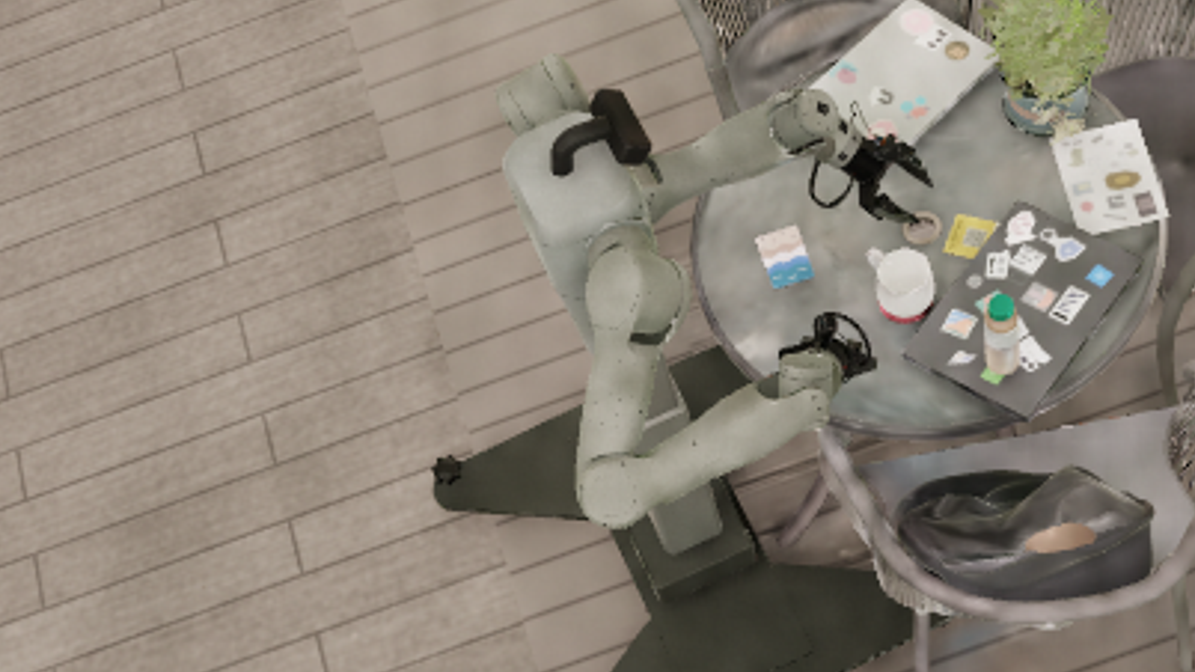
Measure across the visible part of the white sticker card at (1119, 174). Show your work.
Physical size ~ 14.5 cm
Endpoints: (1067, 190), (1149, 165)
Size in pixels = sqrt((1149 - 1067)**2 + (190 - 165)**2) = 86 px
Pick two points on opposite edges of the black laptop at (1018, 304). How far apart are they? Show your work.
Physical size ~ 24.7 cm
Endpoints: (966, 266), (1081, 350)
Size in pixels = sqrt((1081 - 966)**2 + (350 - 266)**2) = 142 px
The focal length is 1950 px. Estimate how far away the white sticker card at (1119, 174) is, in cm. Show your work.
Distance from the camera = focal length * physical size / size in pixels = 1950 * 14.5 / 86 = 328.8 cm
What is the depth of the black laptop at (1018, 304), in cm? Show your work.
Distance from the camera = focal length * physical size / size in pixels = 1950 * 24.7 / 142 = 339.2 cm
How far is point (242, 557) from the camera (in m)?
4.13
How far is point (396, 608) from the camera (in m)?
4.01
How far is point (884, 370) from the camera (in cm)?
322.5
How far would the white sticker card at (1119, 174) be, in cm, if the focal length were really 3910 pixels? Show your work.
Distance from the camera = focal length * physical size / size in pixels = 3910 * 14.5 / 86 = 659.2 cm
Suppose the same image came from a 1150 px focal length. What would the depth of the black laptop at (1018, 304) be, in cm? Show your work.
Distance from the camera = focal length * physical size / size in pixels = 1150 * 24.7 / 142 = 200.0 cm
